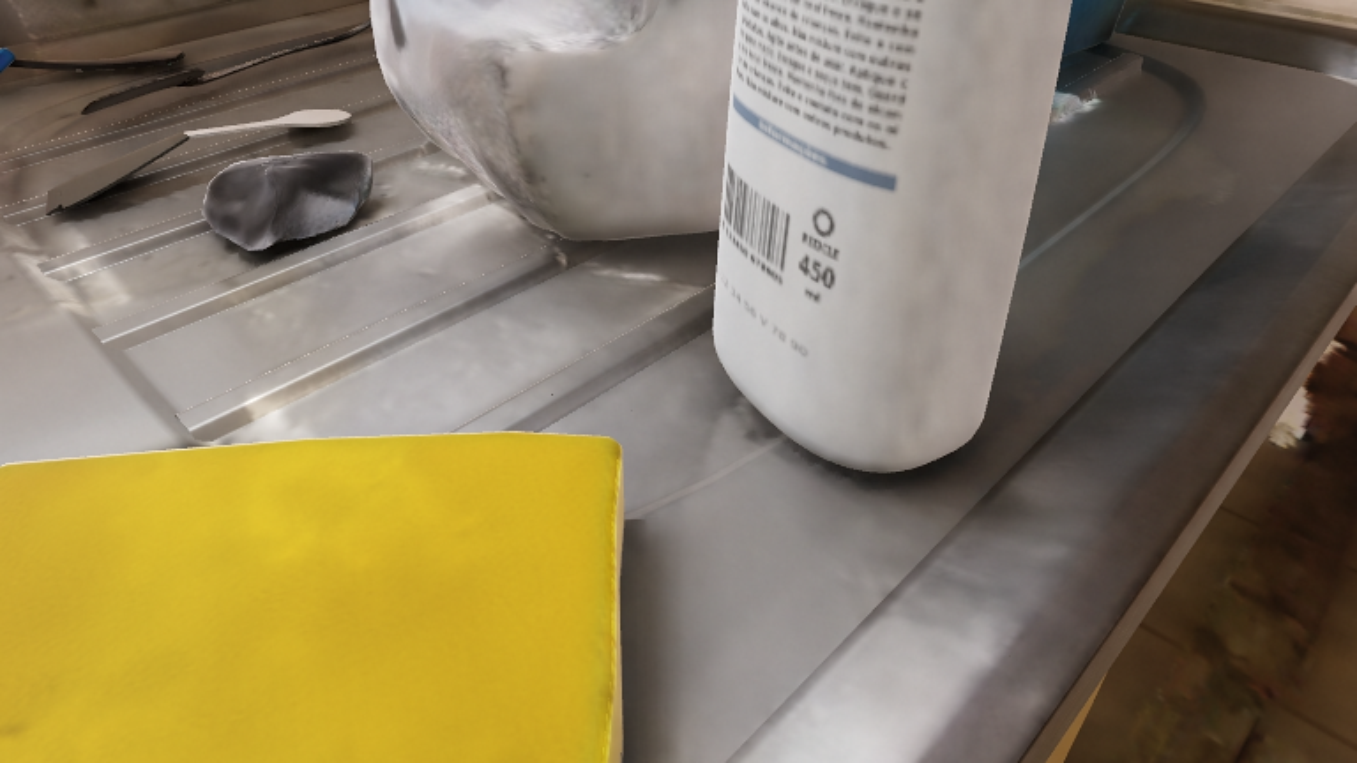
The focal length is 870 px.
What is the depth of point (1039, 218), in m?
0.28
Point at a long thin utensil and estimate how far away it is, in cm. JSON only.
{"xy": [52, 66], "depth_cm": 39.2}
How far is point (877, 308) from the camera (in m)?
0.16
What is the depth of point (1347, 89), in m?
0.36
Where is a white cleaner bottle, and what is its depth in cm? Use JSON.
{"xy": [912, 154], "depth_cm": 13.9}
